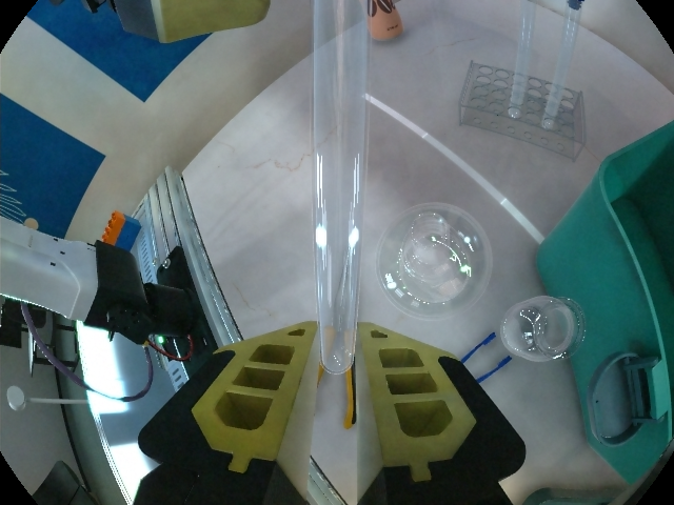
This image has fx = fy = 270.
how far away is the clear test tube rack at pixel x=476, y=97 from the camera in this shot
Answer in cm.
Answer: Its depth is about 20.6 centimeters.
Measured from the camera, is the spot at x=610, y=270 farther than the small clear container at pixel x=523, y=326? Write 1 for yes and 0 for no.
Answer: 0
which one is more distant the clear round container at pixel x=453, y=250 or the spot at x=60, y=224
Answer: The spot at x=60, y=224 is deeper.
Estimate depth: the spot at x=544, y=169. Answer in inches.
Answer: 7.7 inches from the camera.
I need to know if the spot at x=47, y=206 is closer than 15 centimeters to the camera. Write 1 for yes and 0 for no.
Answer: 0
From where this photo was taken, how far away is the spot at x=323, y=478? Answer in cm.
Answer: Close to 21.4 centimeters.
